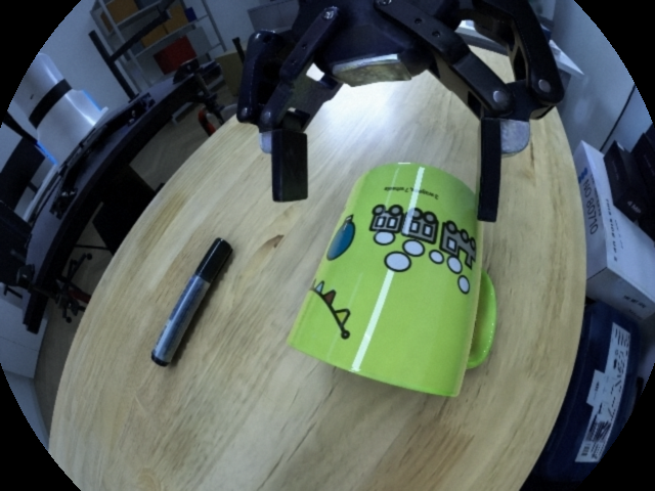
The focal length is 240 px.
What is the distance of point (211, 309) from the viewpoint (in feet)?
0.60

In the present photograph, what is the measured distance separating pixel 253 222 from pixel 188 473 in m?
0.24

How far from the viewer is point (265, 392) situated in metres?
0.14

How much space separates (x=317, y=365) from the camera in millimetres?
148

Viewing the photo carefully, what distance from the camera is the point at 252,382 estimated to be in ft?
0.49

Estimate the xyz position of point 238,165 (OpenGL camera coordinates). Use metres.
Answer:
(-0.108, 0.098, -0.267)

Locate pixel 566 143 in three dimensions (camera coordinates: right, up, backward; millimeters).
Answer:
(338, 144, -195)

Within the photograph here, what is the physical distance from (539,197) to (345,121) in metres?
0.24

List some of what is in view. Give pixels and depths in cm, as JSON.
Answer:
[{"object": "lime green mug", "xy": [401, 295], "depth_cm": 7.7}, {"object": "marker", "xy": [163, 352], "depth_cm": 15.3}]

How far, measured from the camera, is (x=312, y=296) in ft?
0.32

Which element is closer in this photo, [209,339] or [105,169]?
[209,339]

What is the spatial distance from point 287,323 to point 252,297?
0.123 ft

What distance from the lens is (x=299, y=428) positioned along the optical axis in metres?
0.13

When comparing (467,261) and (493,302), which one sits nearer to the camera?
(467,261)

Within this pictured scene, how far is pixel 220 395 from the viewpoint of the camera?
5.75 inches

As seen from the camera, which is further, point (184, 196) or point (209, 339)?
point (184, 196)

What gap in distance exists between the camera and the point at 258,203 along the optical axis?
8.99 inches

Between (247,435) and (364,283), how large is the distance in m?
0.15
